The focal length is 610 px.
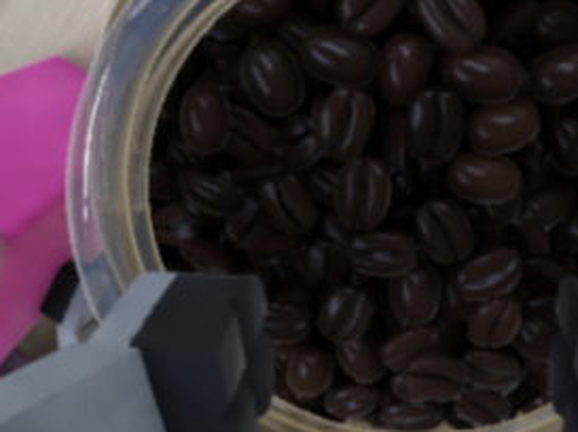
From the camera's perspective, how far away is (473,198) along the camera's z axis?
0.258 ft

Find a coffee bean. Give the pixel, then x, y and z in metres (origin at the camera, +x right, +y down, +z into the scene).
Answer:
[445,231], at (0.022, 0.002, 0.082)

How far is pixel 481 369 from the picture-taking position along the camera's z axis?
0.090 metres

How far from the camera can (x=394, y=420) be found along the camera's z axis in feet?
0.319

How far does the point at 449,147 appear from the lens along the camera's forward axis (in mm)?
76

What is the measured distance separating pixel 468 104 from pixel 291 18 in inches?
1.06

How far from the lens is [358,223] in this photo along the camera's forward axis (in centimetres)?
8.3

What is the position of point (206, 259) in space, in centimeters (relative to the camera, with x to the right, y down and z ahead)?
(-1.3, 0.7, 9.5)

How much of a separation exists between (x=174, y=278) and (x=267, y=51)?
31 millimetres

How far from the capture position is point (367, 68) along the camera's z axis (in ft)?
0.246

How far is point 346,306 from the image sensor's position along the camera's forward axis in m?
0.089

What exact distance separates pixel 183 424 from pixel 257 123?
1.69 inches

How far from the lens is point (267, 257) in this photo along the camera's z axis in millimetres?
94

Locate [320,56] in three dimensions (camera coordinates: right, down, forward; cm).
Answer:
(0.4, -2.0, 7.5)

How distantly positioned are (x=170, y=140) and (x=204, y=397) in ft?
0.157
